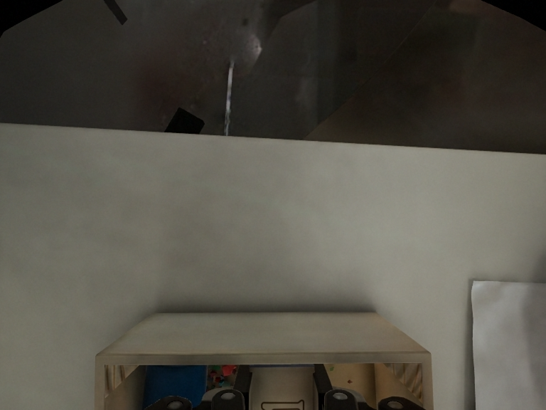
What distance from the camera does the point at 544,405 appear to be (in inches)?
7.25

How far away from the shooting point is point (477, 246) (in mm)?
192

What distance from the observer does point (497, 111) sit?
0.396 metres

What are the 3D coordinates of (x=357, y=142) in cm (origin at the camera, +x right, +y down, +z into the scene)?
(12.7, -9.3, 48.5)

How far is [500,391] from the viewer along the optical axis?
7.13 inches

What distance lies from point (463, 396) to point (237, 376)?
0.136m

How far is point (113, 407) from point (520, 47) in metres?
0.454

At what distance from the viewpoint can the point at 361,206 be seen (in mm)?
194

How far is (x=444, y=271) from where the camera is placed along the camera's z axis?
0.626ft

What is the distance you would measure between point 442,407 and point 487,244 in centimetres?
9.7

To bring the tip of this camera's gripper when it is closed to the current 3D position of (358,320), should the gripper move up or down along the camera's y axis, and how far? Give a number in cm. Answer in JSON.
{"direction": "up", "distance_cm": 2.8}

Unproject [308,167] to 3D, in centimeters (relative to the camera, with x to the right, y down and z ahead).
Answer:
(2.1, -2.3, 19.6)

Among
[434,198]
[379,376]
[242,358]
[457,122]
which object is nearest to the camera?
[242,358]

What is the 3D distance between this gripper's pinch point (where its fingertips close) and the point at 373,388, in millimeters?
57

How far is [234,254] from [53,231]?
10.9 centimetres

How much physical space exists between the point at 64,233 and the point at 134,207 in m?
0.044

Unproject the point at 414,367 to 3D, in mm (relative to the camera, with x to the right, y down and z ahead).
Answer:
(55, 63, 126)

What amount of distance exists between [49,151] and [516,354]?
29.8 cm

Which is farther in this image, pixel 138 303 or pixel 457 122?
pixel 457 122

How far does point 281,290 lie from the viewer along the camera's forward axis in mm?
190

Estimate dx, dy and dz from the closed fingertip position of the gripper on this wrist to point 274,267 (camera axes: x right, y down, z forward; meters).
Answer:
(-0.004, -0.051, 0.027)

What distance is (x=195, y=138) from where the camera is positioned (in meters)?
0.197

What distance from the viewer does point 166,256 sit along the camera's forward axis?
0.628ft

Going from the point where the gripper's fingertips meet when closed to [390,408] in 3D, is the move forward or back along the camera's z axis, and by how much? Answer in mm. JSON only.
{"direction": "back", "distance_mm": 52}

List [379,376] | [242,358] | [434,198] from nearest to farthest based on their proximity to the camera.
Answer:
[242,358], [379,376], [434,198]

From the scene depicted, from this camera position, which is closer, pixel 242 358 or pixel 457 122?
pixel 242 358

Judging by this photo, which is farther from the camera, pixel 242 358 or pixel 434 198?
pixel 434 198
